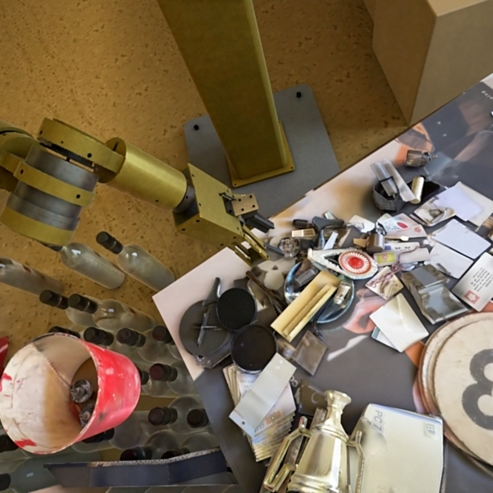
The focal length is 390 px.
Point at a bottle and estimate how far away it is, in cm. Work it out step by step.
Position in the image: (82, 255)
Endpoints: (74, 271), (87, 246)
Size in pixels = sqrt((87 - 74)**2 + (271 - 246)**2) = 28 px
True size ~ 7.4 cm
Distance from the camera = focal length * true size / size in pixels = 390 * 7.4 / 28 = 103.1 cm
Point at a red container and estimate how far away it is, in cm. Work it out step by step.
Position in the image: (42, 418)
Endpoints: (42, 334), (87, 437)
Size in pixels = sqrt((87 - 42)**2 + (437 - 334)**2) = 112 px
True size ~ 17.5 cm
Distance from the camera = focal length * true size / size in pixels = 390 * 17.5 / 112 = 60.9 cm
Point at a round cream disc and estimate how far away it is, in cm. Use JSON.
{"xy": [430, 375], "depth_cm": 57.8}
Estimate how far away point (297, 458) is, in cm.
54.3
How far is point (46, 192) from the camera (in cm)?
33.9
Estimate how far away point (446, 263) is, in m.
0.652
